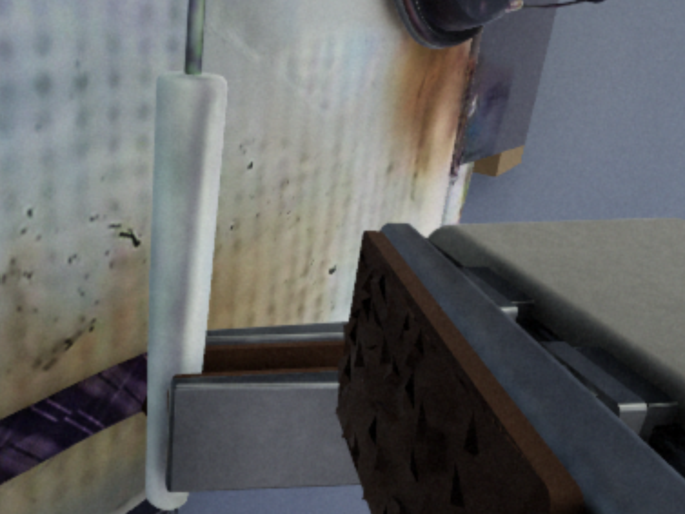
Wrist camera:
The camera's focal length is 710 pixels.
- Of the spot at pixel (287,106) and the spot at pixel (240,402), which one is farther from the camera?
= spot at pixel (287,106)
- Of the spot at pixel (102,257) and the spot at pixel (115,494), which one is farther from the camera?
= spot at pixel (115,494)
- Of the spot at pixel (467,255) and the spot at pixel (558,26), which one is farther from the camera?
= spot at pixel (558,26)
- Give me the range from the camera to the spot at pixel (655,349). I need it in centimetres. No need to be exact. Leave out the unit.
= 16
